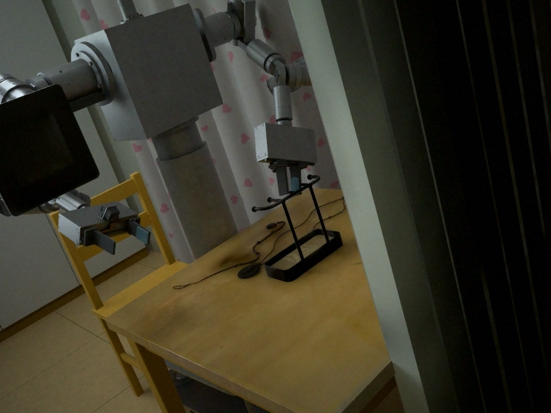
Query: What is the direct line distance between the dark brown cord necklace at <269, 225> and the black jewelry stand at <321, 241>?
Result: 10.5 inches
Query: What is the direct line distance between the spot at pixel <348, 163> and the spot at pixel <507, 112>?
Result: 16.2 inches
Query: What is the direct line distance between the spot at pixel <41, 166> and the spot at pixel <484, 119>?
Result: 30.9 inches
